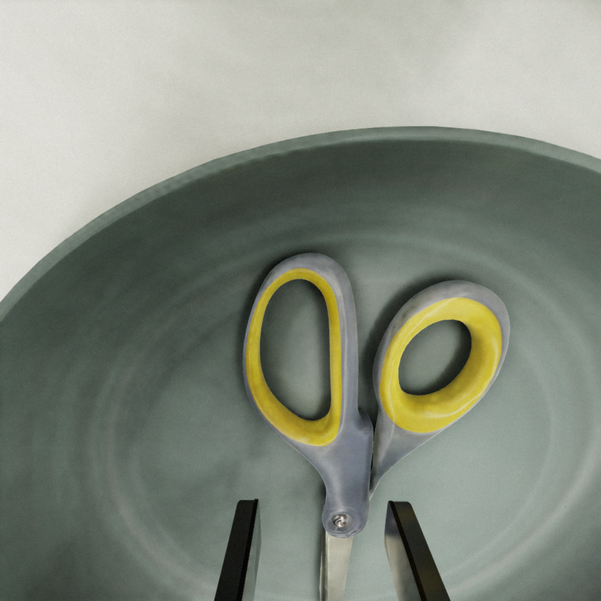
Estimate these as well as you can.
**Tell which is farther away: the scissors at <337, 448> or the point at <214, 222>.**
scissors at <337, 448>

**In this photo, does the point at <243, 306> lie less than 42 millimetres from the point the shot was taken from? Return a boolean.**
false

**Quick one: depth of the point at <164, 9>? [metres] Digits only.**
0.067

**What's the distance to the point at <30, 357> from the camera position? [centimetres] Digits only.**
6.7

